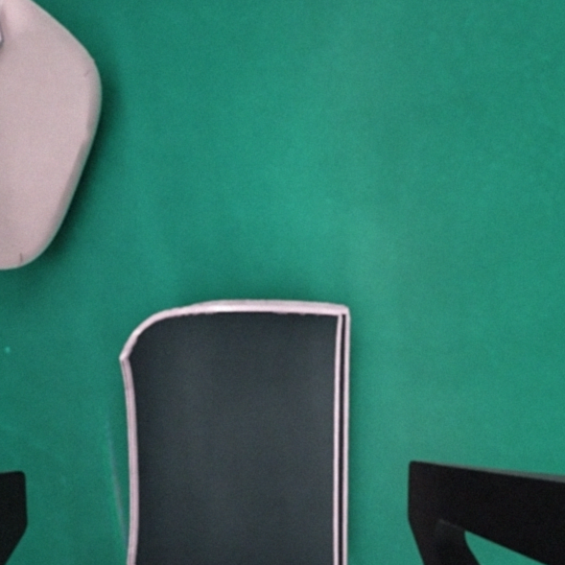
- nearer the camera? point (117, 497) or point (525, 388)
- Point (525, 388).
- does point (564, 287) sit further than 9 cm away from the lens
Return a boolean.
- True
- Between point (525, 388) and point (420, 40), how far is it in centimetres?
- About 12.2 cm.
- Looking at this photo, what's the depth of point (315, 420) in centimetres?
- About 13.0 cm.
